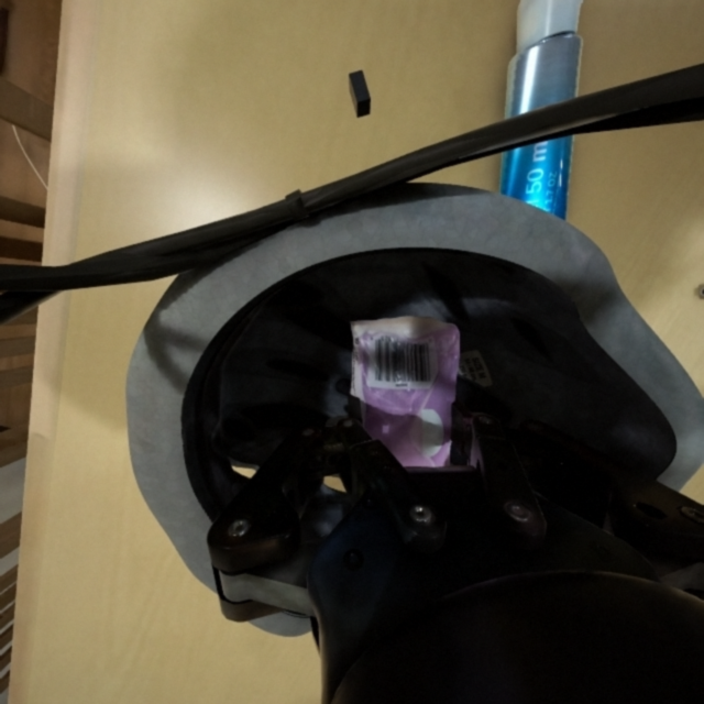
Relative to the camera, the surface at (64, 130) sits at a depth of 17 centimeters.
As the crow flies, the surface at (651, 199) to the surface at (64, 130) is 42 centimeters.
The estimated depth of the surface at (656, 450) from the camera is 12 centimeters.
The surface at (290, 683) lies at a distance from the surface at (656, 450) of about 48 centimeters.
